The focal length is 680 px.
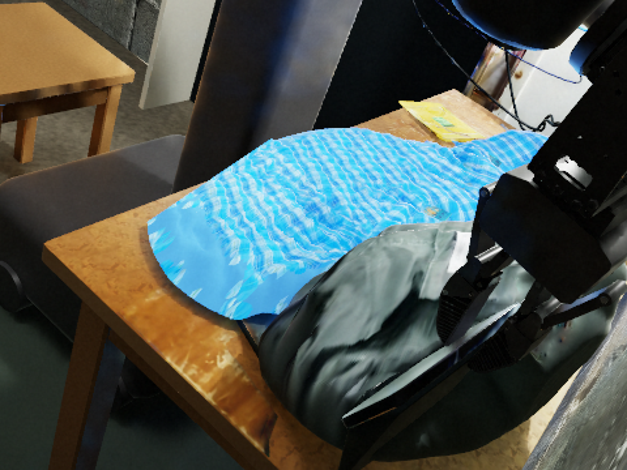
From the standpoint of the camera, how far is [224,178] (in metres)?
0.727

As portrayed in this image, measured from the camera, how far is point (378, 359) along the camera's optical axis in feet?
1.595

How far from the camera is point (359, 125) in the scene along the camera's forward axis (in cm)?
100.2

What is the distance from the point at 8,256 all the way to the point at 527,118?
3.382ft

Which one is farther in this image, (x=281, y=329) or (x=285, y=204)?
(x=285, y=204)

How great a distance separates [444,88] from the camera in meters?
1.642

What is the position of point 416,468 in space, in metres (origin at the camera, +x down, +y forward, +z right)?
(0.188, 0.547, 0.083)

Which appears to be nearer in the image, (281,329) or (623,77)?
(623,77)

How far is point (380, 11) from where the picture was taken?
1.678m

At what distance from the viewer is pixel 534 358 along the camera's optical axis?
526mm

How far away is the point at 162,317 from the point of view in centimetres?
58.1

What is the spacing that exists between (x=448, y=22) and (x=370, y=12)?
21.5 centimetres

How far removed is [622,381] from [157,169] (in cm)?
109.1

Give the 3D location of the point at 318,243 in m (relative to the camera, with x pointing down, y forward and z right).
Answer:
(0.009, 0.694, 0.005)

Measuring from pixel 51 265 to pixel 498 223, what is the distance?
0.395 m

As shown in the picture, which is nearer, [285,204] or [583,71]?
[583,71]

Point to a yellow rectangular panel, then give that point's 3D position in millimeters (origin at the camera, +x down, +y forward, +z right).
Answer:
[448,131], at (-165, 1076, 215)

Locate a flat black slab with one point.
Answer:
(382,402)

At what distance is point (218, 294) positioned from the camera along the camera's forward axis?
0.606m
